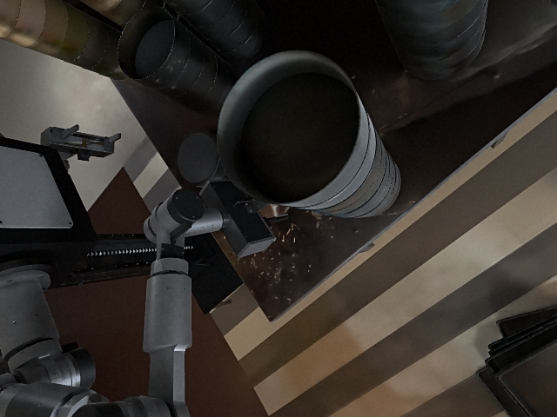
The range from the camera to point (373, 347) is 1.4 meters.
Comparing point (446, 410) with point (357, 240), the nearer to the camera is point (357, 240).
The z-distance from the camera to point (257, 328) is 1.7 meters.
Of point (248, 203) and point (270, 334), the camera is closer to point (248, 203).
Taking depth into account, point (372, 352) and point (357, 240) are 0.9 meters apart.
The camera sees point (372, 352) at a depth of 1.4 meters.
